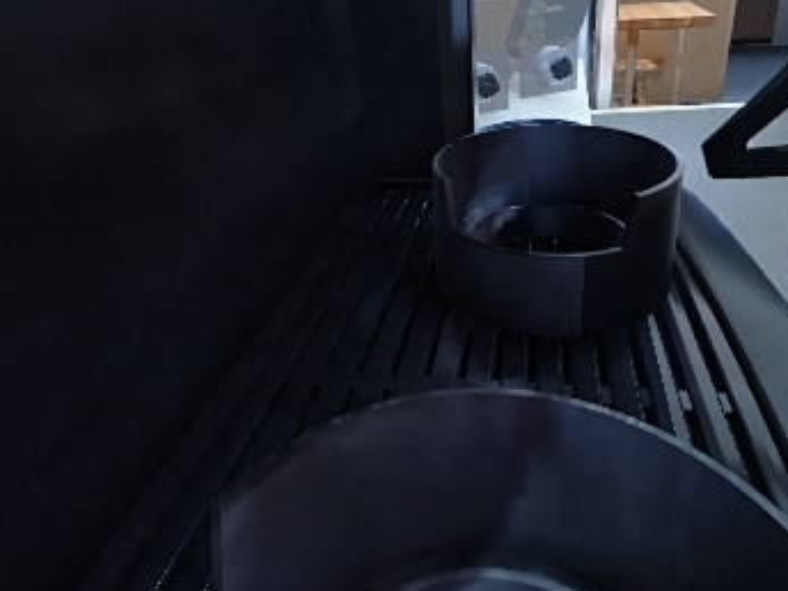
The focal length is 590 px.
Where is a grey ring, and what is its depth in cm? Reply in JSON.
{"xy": [619, 188], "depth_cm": 19.5}
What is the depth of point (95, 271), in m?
0.105
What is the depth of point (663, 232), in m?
0.151
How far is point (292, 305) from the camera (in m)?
0.171
